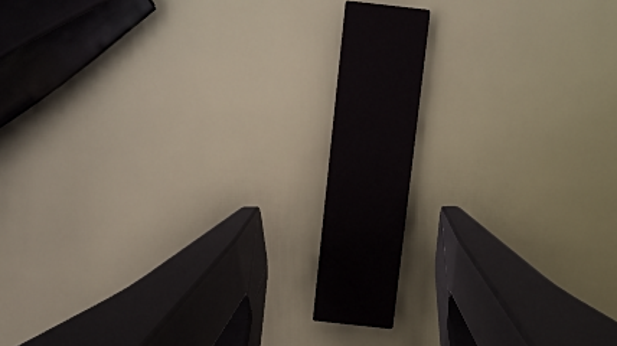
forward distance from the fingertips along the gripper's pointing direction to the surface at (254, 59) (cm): 2.3
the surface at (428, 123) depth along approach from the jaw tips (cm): 1.8
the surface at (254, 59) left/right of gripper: left
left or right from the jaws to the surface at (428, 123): right
